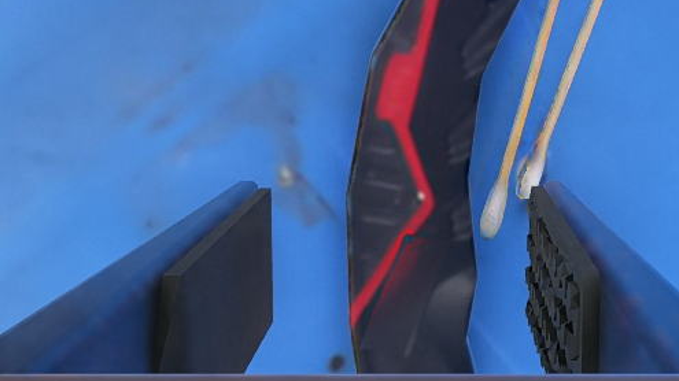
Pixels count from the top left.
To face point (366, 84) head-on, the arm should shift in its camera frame up.
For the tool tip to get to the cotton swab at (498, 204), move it 2 cm right, 0 cm up and 4 cm forward.
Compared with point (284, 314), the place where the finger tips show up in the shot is higher.
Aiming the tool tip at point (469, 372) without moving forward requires 1 cm right and 3 cm down.
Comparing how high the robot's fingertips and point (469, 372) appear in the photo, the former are higher.
